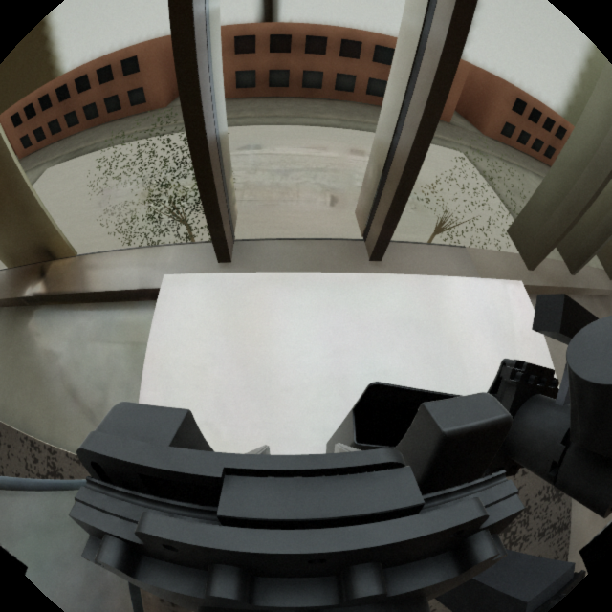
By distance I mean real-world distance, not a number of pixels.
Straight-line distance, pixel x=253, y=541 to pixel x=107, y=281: one hundred fifty-seven centimetres.
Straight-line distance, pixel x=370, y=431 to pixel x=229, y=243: one hundred fifteen centimetres.
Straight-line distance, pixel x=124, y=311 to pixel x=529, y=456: one hundred fifty-seven centimetres.
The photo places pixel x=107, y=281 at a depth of one hundred seventeen centimetres.
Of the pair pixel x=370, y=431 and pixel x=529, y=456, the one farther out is pixel x=370, y=431.
